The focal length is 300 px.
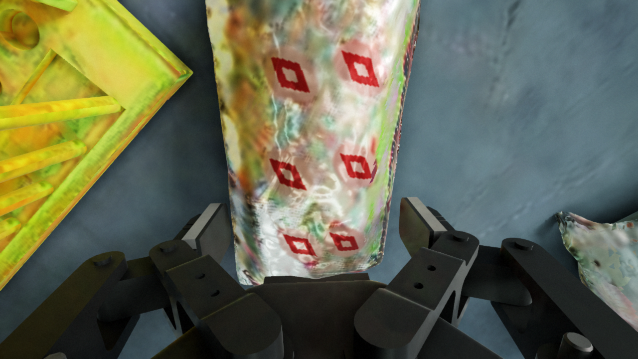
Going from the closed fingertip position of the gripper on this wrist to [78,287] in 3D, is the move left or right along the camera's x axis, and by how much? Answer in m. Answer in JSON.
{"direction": "left", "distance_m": 0.065}

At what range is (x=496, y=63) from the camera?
0.155 metres

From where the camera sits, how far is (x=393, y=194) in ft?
0.581

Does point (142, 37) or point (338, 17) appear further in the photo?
point (142, 37)

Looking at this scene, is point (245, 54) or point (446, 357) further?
point (245, 54)

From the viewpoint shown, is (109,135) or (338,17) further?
(109,135)

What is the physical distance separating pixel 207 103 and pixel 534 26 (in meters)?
0.172

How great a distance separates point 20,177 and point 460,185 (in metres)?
0.243

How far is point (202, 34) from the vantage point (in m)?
0.147

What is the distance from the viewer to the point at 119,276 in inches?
3.68

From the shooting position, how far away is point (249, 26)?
0.113m

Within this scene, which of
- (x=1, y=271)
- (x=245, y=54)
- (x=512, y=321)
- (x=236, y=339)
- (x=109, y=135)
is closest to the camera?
(x=236, y=339)

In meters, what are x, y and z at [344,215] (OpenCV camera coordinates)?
(0.011, 0.015, 0.129)

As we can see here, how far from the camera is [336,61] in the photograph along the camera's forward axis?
0.356ft

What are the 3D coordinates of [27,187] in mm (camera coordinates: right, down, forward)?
(-146, 4, 149)

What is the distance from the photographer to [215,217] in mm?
128

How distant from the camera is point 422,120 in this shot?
0.537ft

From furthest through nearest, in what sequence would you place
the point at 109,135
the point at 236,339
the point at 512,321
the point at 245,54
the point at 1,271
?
the point at 1,271
the point at 109,135
the point at 245,54
the point at 512,321
the point at 236,339

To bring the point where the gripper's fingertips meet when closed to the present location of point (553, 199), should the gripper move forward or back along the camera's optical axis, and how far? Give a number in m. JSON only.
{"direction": "forward", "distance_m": 0.027}

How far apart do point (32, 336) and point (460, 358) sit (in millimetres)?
94

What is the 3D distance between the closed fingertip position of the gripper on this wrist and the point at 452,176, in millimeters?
85

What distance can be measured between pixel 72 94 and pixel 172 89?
0.048 meters

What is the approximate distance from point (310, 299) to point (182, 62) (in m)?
0.133

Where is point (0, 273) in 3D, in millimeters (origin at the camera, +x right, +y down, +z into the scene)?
(-183, 54, 171)

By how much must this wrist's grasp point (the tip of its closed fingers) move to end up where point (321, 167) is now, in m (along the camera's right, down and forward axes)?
(0.003, -0.022, -0.035)

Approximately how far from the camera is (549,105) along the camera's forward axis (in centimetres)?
16.3
